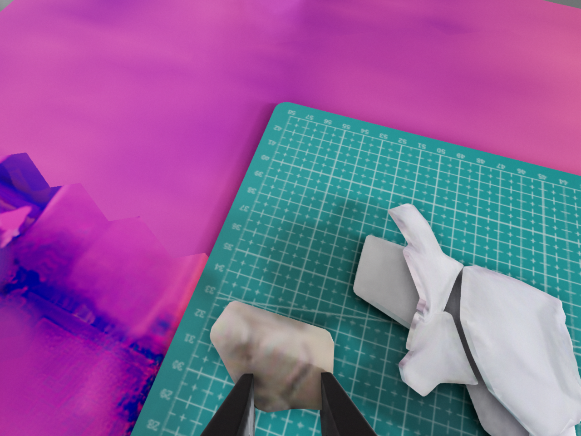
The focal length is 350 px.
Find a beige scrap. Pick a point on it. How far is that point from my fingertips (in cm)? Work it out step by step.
Where the fingertips would meet: pixel (287, 390), depth: about 10.1 cm
Beige scrap: pixel (288, 343), depth: about 10.3 cm
Forward = object depth - fingertip depth = 10.3 - 10.1 = 0.2 cm
Right of the fingertips: about 0.0 cm
Down from the fingertips: about -1.3 cm
Distance = sqrt(forward^2 + right^2 + down^2) = sqrt(0.2^2 + 0.0^2 + (-1.3)^2) = 1.3 cm
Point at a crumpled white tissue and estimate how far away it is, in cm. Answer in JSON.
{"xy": [519, 356], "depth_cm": 10.9}
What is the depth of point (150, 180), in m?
0.175
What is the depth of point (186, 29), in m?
0.229
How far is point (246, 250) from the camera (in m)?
0.152
